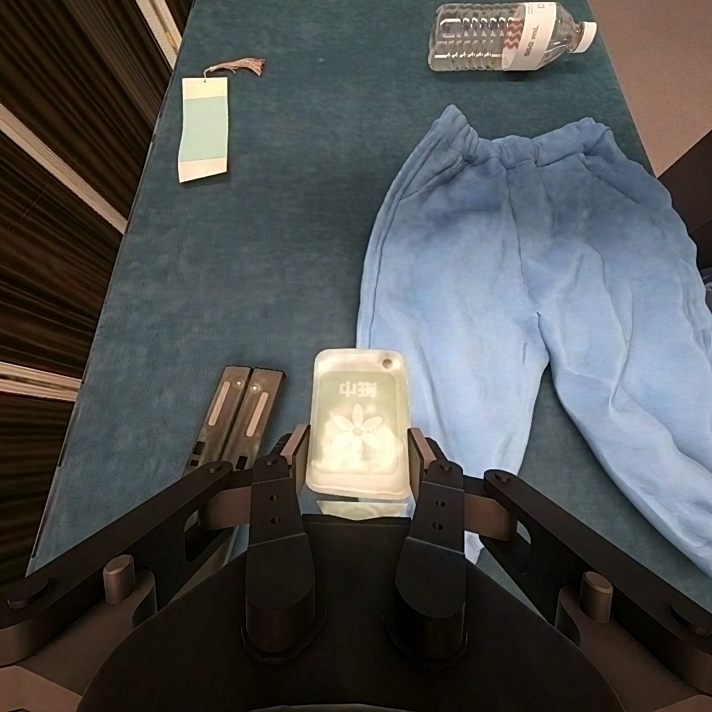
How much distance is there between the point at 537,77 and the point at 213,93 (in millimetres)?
498

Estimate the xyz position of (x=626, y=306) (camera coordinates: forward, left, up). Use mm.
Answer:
(290, -281, 52)

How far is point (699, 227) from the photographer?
0.428m

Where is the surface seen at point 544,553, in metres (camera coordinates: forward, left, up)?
(0.074, -0.050, -0.052)

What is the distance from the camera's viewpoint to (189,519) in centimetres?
24.9

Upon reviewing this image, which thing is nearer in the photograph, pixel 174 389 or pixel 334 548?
pixel 334 548

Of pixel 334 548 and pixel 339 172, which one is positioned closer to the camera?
pixel 334 548

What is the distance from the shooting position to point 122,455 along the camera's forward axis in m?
0.281

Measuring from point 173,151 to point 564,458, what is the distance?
0.621 m

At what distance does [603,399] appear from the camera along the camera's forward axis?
0.254 m

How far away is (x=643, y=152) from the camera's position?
382 millimetres

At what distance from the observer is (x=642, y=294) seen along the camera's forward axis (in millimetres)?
297

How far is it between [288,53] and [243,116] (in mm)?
154

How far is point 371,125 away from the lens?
407 mm

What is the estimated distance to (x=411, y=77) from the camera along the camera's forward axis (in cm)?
43.5

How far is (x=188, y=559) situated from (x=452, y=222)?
349 mm

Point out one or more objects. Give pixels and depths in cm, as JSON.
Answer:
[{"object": "clear plastic bottle", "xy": [486, 26], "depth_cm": 37.9}, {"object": "pale green bookmark", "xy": [206, 133], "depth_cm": 40.7}]

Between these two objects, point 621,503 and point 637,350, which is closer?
point 621,503
